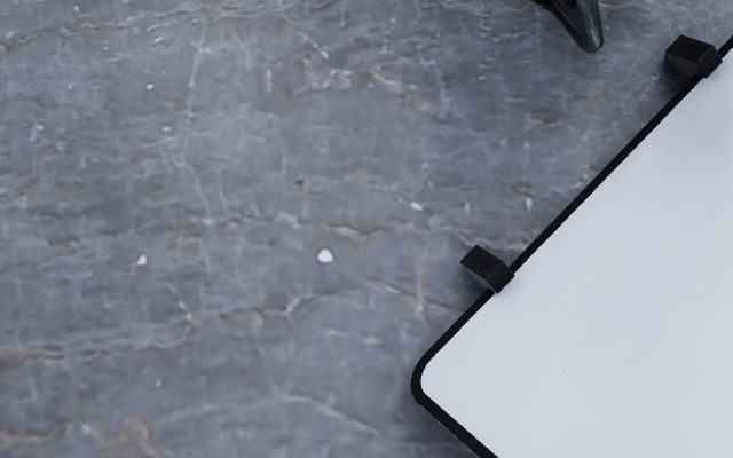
Question: Estimate how far from the lens the whiteboard stand at (698, 56) is.
(A) 784 mm (B) 394 mm
Answer: A

Question: What is the distance between the whiteboard stand at (698, 56) and the point at (463, 107), measured point to point?
(A) 56 mm (B) 127 mm (C) 84 mm
Answer: B

Question: Please compute the straight-line distance between the point at (88, 132) and the point at (294, 450).
(A) 209 mm (B) 101 mm
Answer: A

